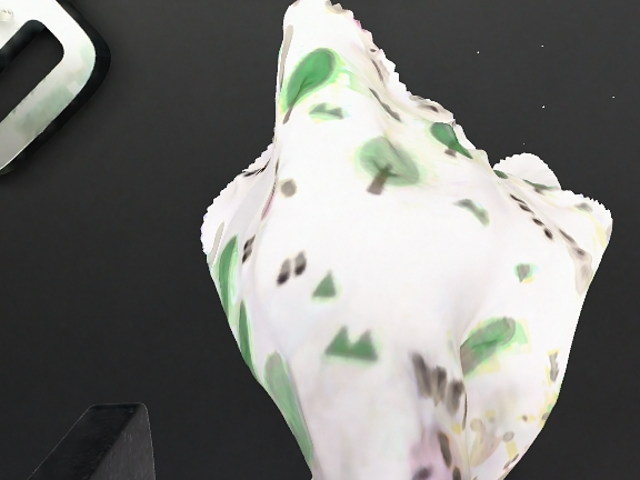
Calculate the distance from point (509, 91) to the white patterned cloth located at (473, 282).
Approximately 0.287 m
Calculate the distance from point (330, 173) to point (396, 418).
Approximately 0.046 m
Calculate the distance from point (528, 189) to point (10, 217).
Approximately 0.366 m
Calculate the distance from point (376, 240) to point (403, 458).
Approximately 0.033 m
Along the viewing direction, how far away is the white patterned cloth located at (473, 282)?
Approximately 0.086 m
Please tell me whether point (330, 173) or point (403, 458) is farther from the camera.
Point (330, 173)
